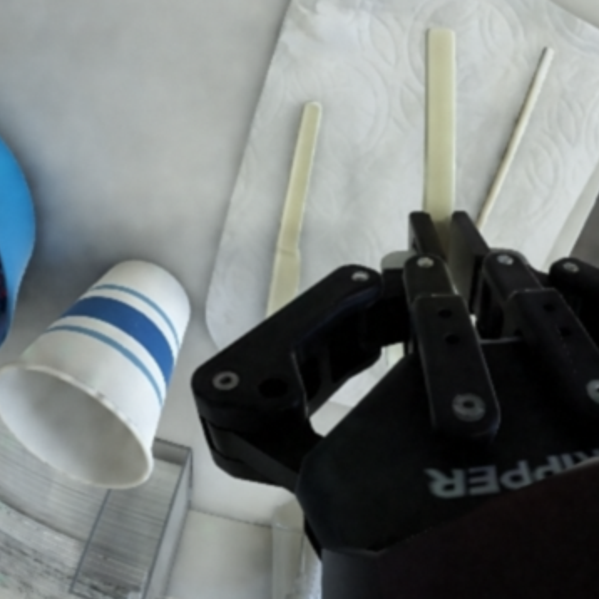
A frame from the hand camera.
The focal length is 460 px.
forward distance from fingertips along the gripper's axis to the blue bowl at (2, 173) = 5.2cm
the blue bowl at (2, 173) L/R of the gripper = Left
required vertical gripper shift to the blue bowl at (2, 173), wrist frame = 1.4cm up
